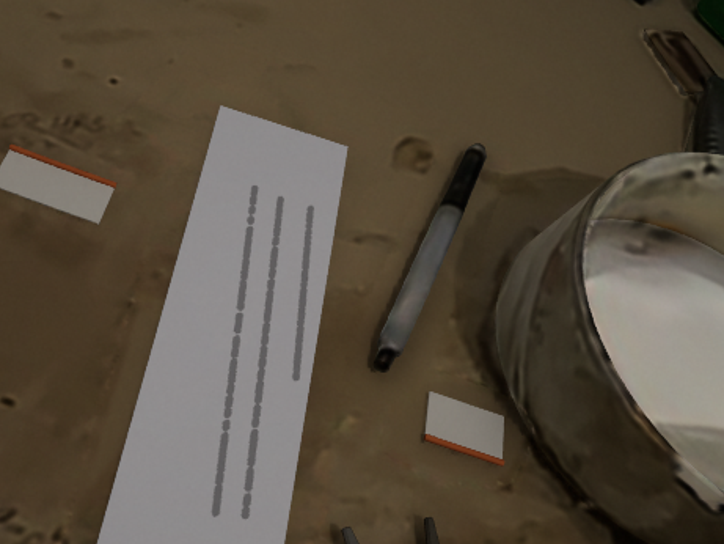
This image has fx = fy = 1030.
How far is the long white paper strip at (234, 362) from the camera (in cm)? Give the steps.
Physical size ≈ 5.4 cm
Opposite edges: (153, 340), (310, 383)
Apparent size = √((310 − 153)² + (383 − 340)²) = 163 px
Distance = focal length × physical size ÷ apparent size = 1030 × 5.4 ÷ 163 = 34.1 cm
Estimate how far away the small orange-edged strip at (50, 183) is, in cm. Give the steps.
Physical size ≈ 4.0 cm
Opposite edges: (1, 165), (108, 204)
Apparent size = √((108 − 1)² + (204 − 165)²) = 114 px
Distance = focal length × physical size ÷ apparent size = 1030 × 4.0 ÷ 114 = 36.1 cm
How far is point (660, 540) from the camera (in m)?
0.332
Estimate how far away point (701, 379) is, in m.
0.385
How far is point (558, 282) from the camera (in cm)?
33.2
